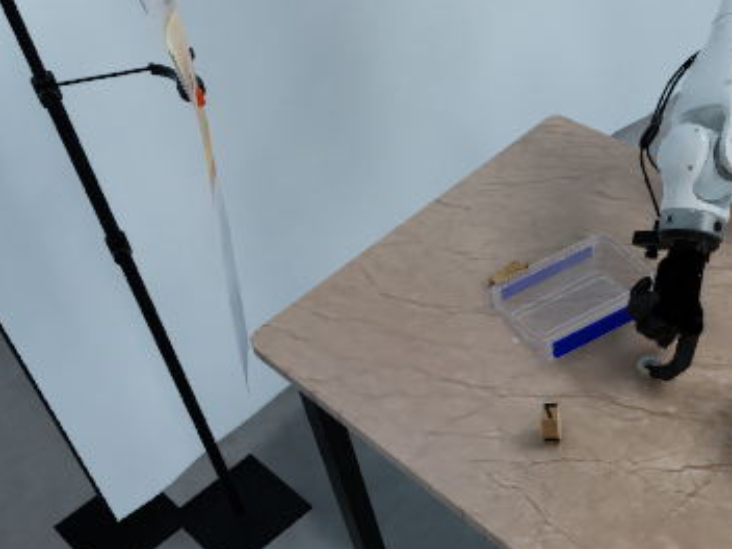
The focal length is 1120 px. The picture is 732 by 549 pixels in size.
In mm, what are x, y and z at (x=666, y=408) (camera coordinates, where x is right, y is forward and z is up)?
(377, 1391, -168)

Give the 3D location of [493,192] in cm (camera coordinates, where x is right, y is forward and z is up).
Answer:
(20.2, 178.9, 12.8)

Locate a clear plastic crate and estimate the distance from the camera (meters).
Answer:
(589,281), 1.587 meters

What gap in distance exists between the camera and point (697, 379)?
1416 millimetres

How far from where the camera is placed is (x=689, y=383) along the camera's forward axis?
55.66 inches

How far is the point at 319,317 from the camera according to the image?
5.407ft

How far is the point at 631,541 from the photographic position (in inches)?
49.37

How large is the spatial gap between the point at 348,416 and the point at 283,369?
5.61 inches

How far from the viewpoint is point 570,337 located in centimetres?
146.1

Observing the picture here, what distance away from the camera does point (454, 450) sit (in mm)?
1408

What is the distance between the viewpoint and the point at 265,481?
2.398 m

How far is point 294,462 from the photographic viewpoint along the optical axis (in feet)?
7.991
